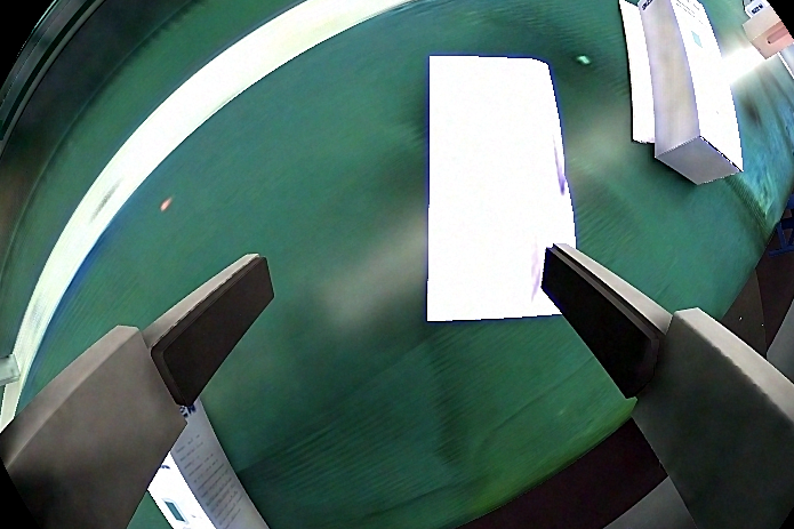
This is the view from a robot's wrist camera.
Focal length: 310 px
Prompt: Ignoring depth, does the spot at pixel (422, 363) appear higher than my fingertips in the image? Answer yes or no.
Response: No

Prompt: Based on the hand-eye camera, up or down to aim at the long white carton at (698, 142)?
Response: Up

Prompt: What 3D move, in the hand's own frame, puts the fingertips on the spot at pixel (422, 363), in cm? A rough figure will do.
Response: Right: 1cm, down: 7cm, forward: 5cm

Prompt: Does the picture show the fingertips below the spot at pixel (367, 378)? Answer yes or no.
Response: No

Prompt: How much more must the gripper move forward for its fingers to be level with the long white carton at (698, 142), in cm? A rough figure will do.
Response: 6cm

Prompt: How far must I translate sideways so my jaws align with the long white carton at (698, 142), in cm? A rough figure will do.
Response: Right: 17cm

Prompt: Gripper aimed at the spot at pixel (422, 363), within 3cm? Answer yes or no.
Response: No

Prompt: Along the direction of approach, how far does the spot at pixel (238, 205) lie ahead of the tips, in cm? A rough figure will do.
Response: 9cm

